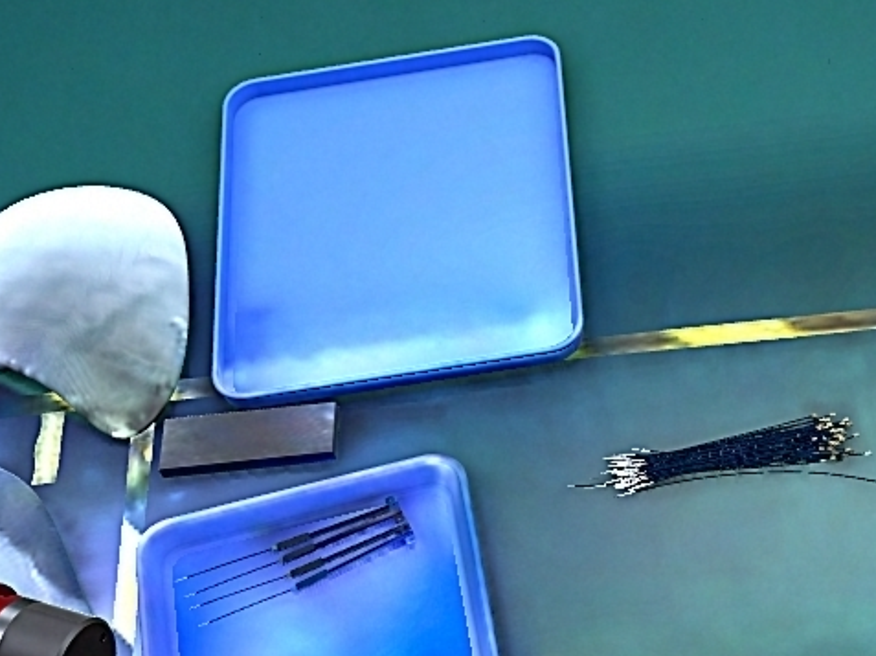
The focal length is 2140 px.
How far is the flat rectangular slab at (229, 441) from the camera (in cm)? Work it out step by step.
True size ~ 13.9 cm
Edges: (160, 448), (337, 431)
Size in the image = sqrt((337 - 160)**2 + (448 - 431)**2) = 178 px
Depth = focal length * true size / size in the image = 2140 * 13.9 / 178 = 167.1 cm
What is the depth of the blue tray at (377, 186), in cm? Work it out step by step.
True size ~ 29.5 cm
Edges: (216, 248), (572, 194)
Size in the image = sqrt((572 - 216)**2 + (248 - 194)**2) = 360 px
Depth = focal length * true size / size in the image = 2140 * 29.5 / 360 = 175.4 cm
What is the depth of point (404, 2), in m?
1.91
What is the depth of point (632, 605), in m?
1.53
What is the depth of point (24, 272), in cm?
174.9
